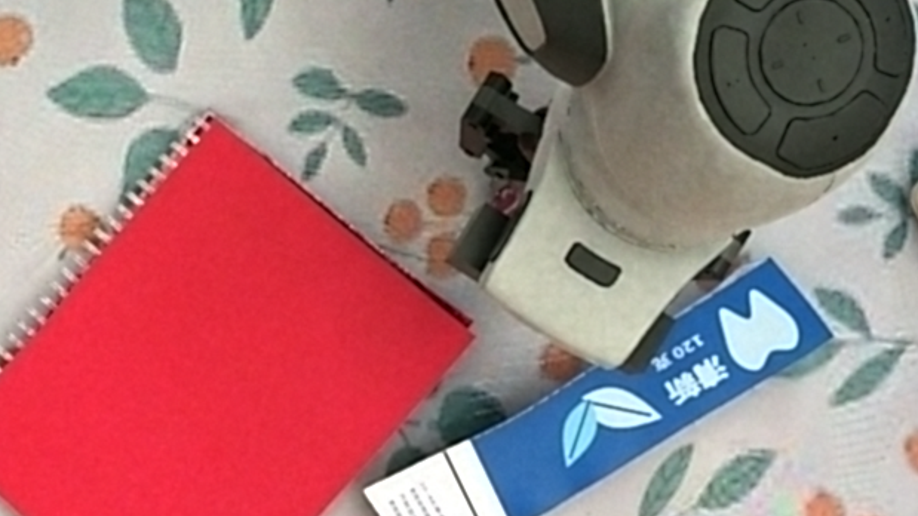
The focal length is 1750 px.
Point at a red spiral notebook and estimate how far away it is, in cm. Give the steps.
Location: (300, 355)
Edges: (79, 274), (337, 496)
Size in pixels = √((337 − 79)² + (496 − 274)²) = 340 px
Actual size ≈ 16.6 cm
Distance = focal length × actual size / size in pixels = 1750 × 16.6 / 340 = 85.4 cm
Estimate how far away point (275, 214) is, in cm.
85.8
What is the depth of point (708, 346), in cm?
83.3
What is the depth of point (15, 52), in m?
0.867
